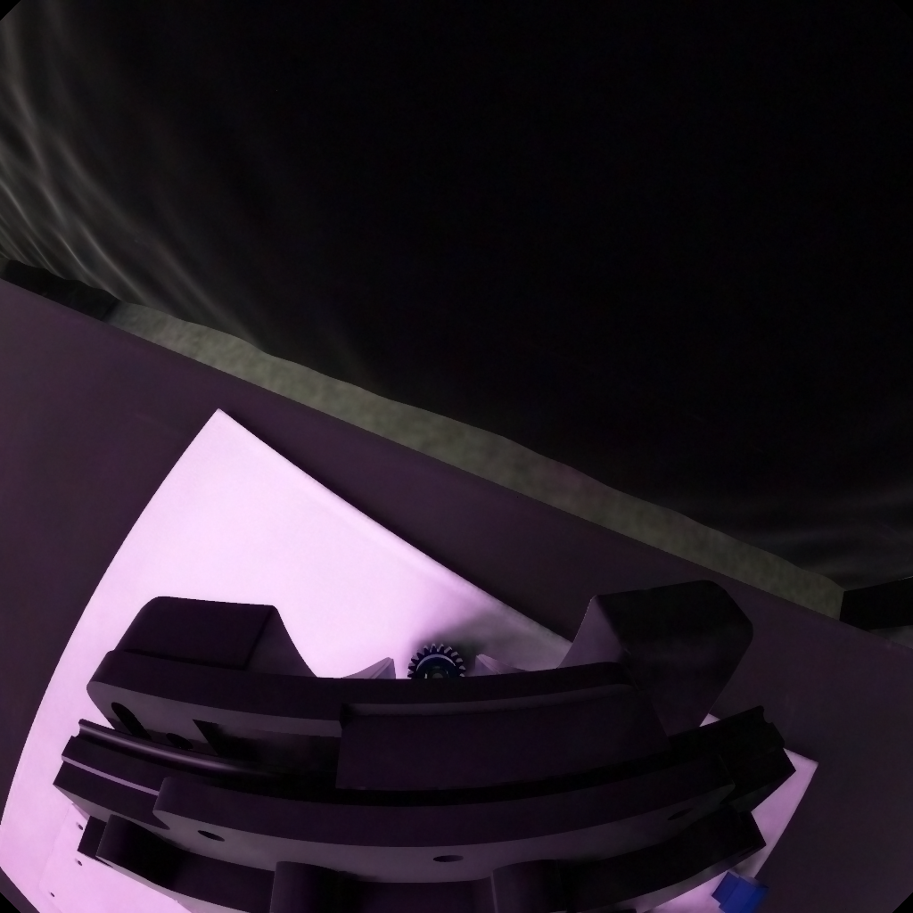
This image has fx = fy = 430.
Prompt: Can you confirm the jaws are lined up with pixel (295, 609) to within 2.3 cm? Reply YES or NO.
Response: NO

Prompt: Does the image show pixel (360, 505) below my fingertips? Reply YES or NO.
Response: NO

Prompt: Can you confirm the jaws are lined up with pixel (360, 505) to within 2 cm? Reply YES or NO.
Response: NO

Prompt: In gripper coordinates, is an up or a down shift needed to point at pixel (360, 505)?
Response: up

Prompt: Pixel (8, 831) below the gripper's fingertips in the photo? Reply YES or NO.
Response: YES

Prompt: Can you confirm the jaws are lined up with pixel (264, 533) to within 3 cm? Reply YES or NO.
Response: NO

